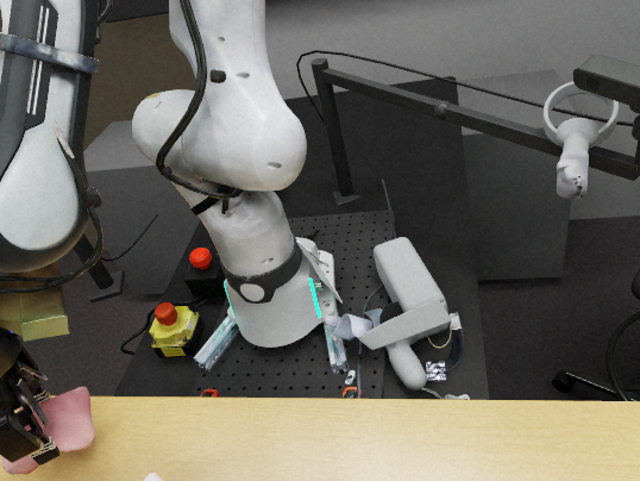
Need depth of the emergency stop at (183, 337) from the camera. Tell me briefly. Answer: 0.902 meters.
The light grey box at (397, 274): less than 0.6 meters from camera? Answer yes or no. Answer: no
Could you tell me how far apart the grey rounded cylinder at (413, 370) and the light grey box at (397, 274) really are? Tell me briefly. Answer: roughly 0.160 meters
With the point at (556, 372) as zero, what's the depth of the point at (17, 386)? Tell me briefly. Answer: -1.176 meters, approximately.
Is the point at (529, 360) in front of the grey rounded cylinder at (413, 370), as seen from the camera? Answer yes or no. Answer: no
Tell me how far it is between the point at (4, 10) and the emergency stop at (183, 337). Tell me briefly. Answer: The distance is about 0.603 meters.
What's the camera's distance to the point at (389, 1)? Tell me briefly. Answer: The depth is 1.812 meters.
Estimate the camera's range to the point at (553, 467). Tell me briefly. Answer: Its depth is about 0.506 meters.
